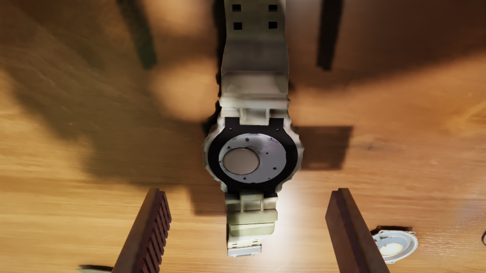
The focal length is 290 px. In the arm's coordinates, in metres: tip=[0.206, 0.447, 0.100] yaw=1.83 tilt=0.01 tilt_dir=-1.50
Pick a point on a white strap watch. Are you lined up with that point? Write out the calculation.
White strap watch: pixel (246, 123)
Spot straight below the gripper: (247, 164)
Offset right in the picture: about -0.001 m
Offset up in the picture: about 0.028 m
Picture right, in the arm's axes = (cos(yaw), sin(yaw)) = (cos(1.83), sin(1.83)) = (-0.256, 0.967)
Picture up, in the arm's axes = (-sin(yaw), cos(yaw)) = (-0.967, -0.256)
Move = offset right * picture right + offset up * picture up = -0.001 * (-0.256, 0.967) + 0.028 * (-0.967, -0.256) = (-0.027, -0.008) m
Target = tip + move = (0.206, 0.447) + (-0.027, -0.008) = (0.179, 0.439) m
Length of the move = sqrt((-0.027)^2 + (-0.008)^2) = 0.028 m
Lined up (within 0.02 m)? 0.028 >= 0.02, so no
